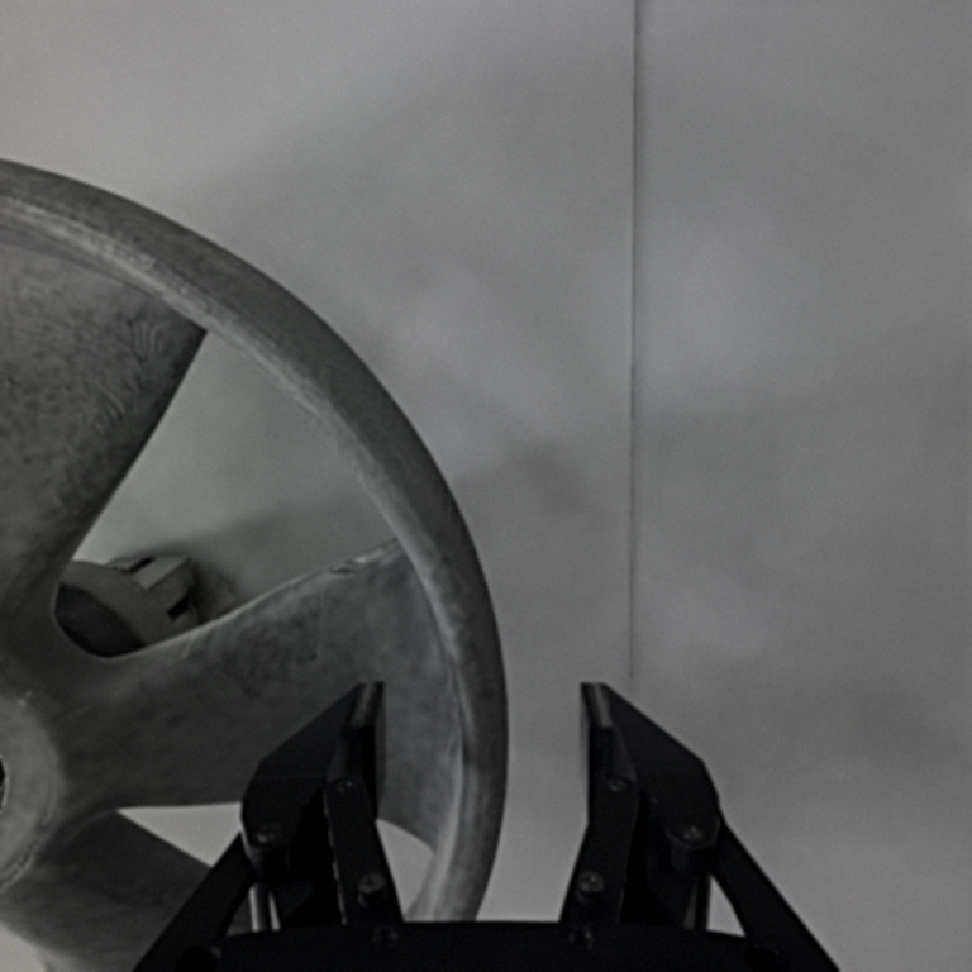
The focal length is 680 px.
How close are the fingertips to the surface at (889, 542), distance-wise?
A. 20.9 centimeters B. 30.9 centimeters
A.
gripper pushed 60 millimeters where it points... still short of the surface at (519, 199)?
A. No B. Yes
B.
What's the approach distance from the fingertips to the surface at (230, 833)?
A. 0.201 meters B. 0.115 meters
B.
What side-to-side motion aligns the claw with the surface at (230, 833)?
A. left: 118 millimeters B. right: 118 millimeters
A.
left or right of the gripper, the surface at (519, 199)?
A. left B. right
B.
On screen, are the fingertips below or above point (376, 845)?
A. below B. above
B.
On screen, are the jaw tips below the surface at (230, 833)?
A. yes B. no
B.
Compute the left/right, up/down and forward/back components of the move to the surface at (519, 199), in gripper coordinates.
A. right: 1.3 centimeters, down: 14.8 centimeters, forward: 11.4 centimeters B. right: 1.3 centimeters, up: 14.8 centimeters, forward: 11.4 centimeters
B.
